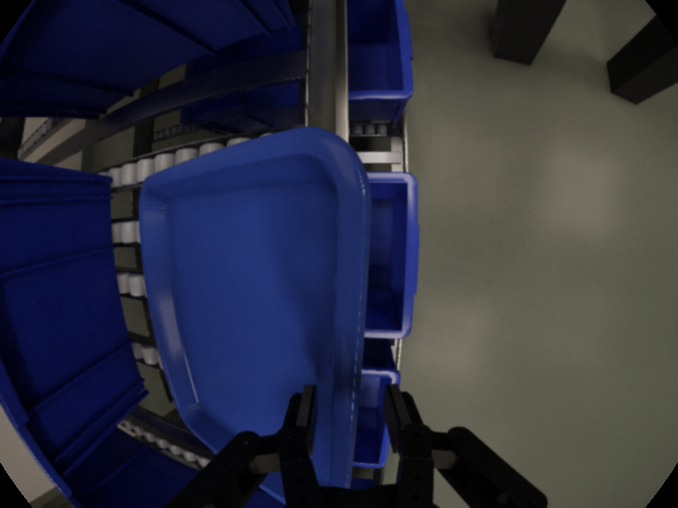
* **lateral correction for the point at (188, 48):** Left
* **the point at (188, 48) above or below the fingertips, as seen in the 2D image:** Above
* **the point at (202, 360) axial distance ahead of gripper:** 0.104 metres
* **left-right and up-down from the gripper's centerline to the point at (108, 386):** Left 0.305 metres, down 0.100 metres
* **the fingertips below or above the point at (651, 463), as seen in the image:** Above
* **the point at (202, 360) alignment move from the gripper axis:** Left 0.150 metres, down 0.043 metres
